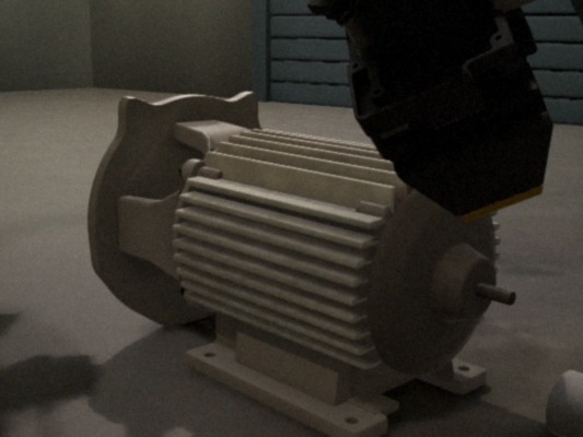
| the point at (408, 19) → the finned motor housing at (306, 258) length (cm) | 26.8 |
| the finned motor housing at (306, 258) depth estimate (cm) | 53.3 |
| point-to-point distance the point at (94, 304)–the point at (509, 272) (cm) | 44.3 |
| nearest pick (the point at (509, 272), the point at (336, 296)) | point at (336, 296) |
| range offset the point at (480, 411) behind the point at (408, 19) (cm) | 28.7 |
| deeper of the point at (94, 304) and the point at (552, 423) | point at (94, 304) |
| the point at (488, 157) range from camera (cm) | 30.8 |
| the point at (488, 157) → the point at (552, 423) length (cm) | 27.6 |
